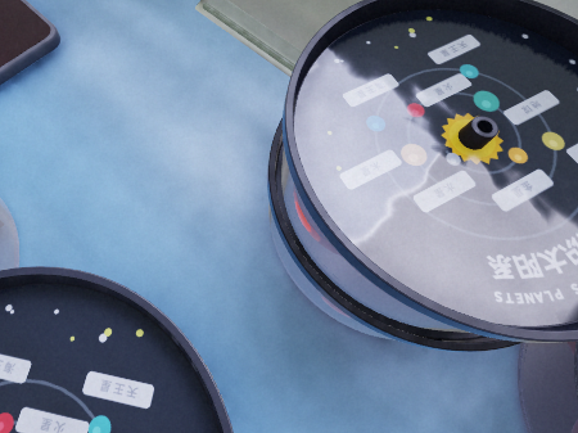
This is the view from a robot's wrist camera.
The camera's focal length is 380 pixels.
From where the picture was taken, the spot at column 22, row 258 is about 6.5 inches away.
The spot at column 180, row 235 appears at a camera distance of 7.3 inches.
Looking through the camera, the round black container seen at column 551, row 427 is about 6.6 inches away.
Along the camera's viewing axis, the spot at column 563, row 257 is 5.1 inches out.
From the camera's viewpoint, the closer of the spot at column 175, row 300 and the spot at column 208, row 397 is the spot at column 208, row 397.
The spot at column 563, row 257 and the round black container seen at column 551, row 427 sit about 3.1 inches from each other.
The spot at column 175, row 300 lies at a distance from the spot at column 180, row 235 of about 1.2 inches.
The spot at column 235, row 195 sits 7.8 inches from the camera.
